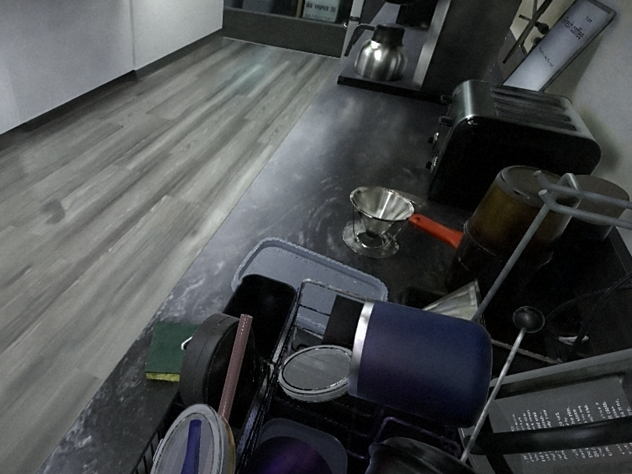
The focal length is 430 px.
Q: Which of the grey rectangular sign at (597,14) and the metal coffee dripper at (382,208) is at the greater distance from the camera?
A: the grey rectangular sign
Q: Ranking the spot at (60,410) and the large dark blue mug at (427,360) by distance from the camera, which comes out farther?
A: the spot at (60,410)
Q: Compute the depth of the clear lid at (203,464) in camera coordinates. No need to be exact.
A: 0.27 m
Q: Who's closer to the camera, the steel coffee carafe at (376,57) or the spot at (496,217)?
A: the spot at (496,217)
Q: What's the distance to the spot at (255,370) from the camera position? No need to be exact.
A: 0.38 m
Q: distance camera the spot at (492,191)
No need to be exact.
A: 0.65 m
Q: Depth of the spot at (530,114) from the viewer? No need to be exact.
A: 0.91 m
Q: From where the camera is, is the spot at (213,396) the more distant one compared to the spot at (476,19)? Answer yes or no.
A: no
